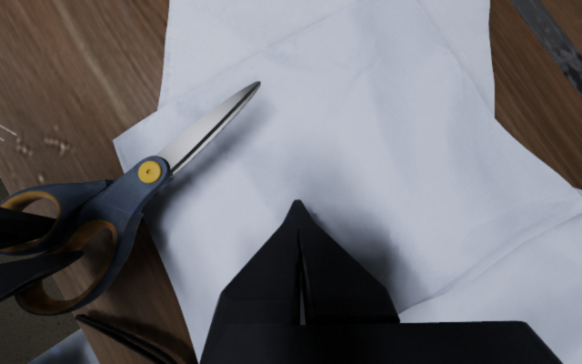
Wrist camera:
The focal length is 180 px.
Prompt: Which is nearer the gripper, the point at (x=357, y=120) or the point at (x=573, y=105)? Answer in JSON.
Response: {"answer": "point at (x=357, y=120)"}

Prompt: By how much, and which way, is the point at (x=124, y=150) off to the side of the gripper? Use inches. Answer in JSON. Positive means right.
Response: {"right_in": -5.5}

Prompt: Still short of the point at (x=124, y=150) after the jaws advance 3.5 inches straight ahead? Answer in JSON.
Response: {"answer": false}

